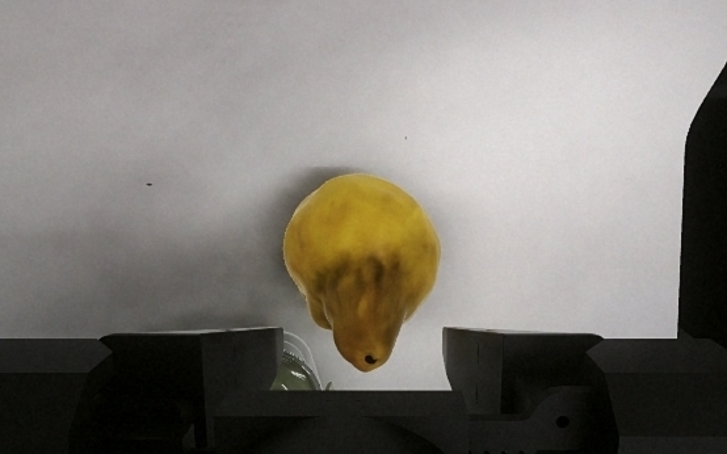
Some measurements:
Comparing the yellow pear near (366,227) and point (471,92), the smaller distance from the camera belongs to the yellow pear near (366,227).
The distance between the camera and point (517,183) comes out to 10.6 inches.
From the viewpoint of this photo, point (568,441) is 4.7 inches away.
The image puts point (613,336) at a depth of 11.4 inches.
The camera is separated from point (382,261) by 8.6 inches.
